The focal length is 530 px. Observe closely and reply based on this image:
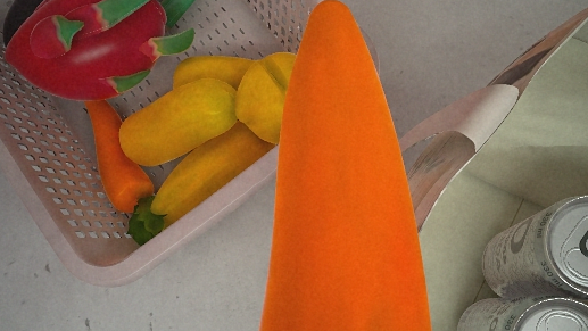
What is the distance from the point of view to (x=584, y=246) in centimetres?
27.2

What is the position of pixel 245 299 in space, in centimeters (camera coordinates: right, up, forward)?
(-4.1, -11.3, 43.8)

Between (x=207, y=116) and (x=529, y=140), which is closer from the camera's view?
(x=529, y=140)

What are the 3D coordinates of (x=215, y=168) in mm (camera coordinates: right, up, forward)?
(-61, -3, 414)

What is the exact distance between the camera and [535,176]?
400mm

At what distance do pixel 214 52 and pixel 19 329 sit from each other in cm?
29.9

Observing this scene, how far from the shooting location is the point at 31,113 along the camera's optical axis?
445 millimetres

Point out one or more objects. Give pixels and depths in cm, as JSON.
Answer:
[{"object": "red dragon fruit", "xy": [116, 27], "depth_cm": 41.8}, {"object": "silver can", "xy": [563, 250], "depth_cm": 27.4}, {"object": "yellow elongated food", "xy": [206, 105], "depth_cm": 39.5}, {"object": "orange carrot", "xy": [349, 325], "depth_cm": 9.2}, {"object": "plastic basket", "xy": [122, 267], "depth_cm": 34.9}]

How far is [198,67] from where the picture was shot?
17.56 inches

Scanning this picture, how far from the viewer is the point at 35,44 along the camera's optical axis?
0.410 meters

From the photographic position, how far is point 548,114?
1.035ft

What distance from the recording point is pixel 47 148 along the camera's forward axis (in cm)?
42.5

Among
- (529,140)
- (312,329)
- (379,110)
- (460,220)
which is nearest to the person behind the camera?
(312,329)

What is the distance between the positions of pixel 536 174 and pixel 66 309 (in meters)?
0.403

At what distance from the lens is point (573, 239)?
0.275 metres

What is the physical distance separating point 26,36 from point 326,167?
0.389 meters

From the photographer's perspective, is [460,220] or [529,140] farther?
[460,220]

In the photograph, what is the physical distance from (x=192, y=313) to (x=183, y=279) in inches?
1.18
